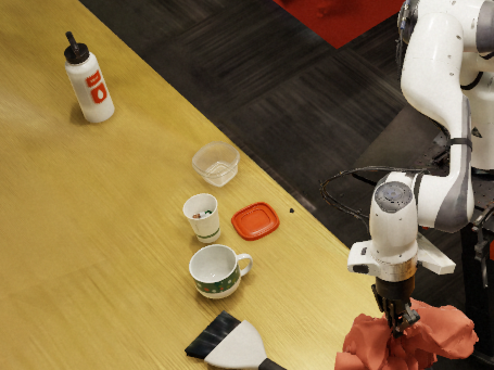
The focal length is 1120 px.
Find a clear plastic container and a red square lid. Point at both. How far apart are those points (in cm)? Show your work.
Clear plastic container: at (222, 154), depth ≈ 304.0 cm
Red square lid: at (252, 219), depth ≈ 289.7 cm
Gap in the image plane ≈ 19.7 cm
Depth gap = 304.0 - 289.7 = 14.3 cm
Straight-line distance = √(gap in the image plane² + depth gap²) = √(19.7² + 14.3²) = 24.3 cm
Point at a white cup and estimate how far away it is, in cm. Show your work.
Location: (204, 234)
Edge pixels: (198, 194), (204, 242)
Apparent span = √((204 - 198)² + (242 - 194)²) = 48 px
Physical span ≈ 12.6 cm
Depth = focal length · physical span / apparent span = 1120 · 12.6 / 48 = 294.0 cm
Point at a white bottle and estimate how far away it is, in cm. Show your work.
Location: (93, 79)
Edge pixels: (76, 94), (105, 83)
Apparent span = √((105 - 76)² + (94 - 83)²) = 31 px
Physical span ≈ 8.8 cm
Depth = focal length · physical span / apparent span = 1120 · 8.8 / 31 = 317.9 cm
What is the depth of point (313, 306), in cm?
268.4
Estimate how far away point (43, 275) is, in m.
2.888
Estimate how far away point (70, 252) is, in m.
2.928
